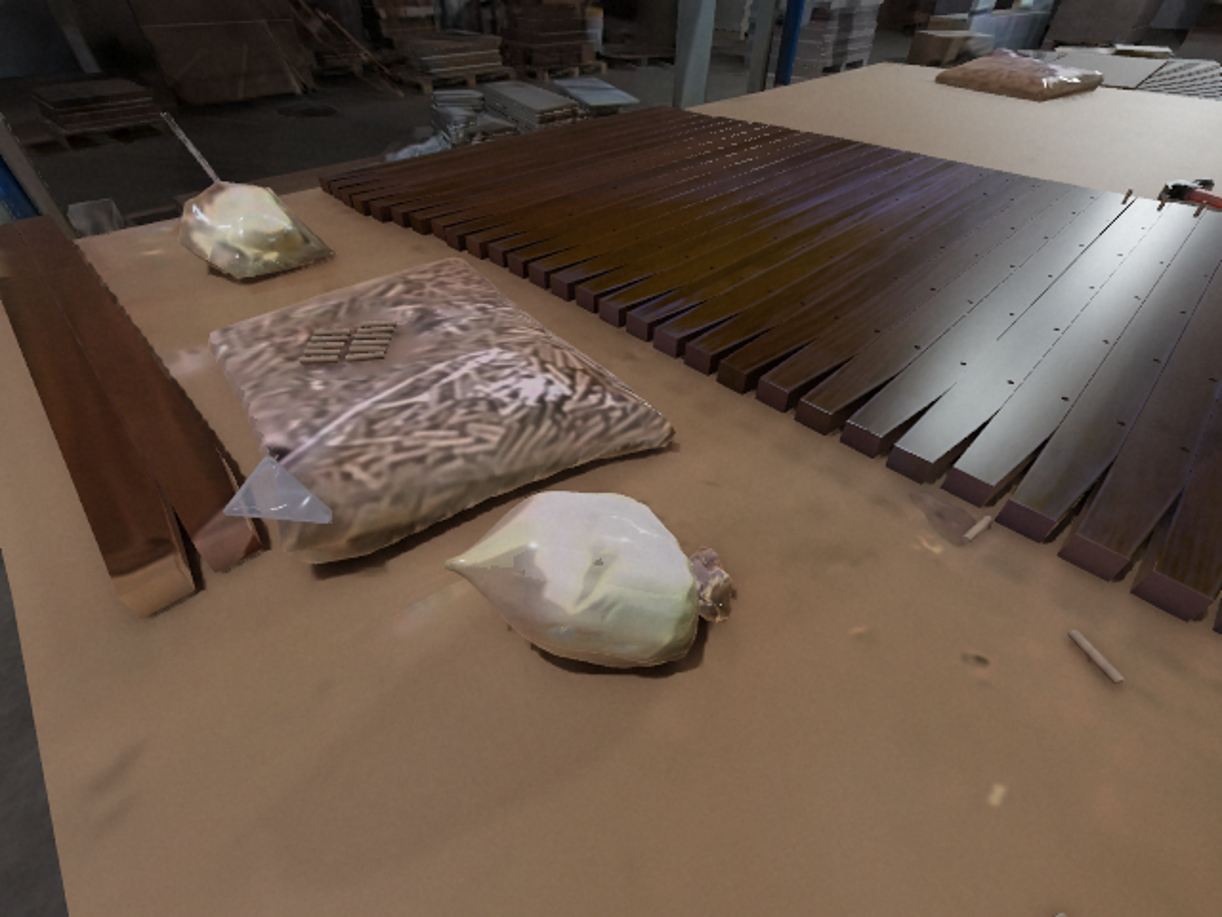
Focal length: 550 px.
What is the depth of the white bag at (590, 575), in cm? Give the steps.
Physical size ≈ 11.6 cm
Opposite edges: (502, 518), (692, 641)
Size in pixels = √((692 − 502)² + (641 − 518)²) = 226 px
Depth = focal length × physical size ÷ size in pixels = 550 × 11.6 ÷ 226 = 28.2 cm
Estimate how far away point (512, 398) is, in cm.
39.4
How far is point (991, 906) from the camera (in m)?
0.23
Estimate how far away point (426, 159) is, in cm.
96.7
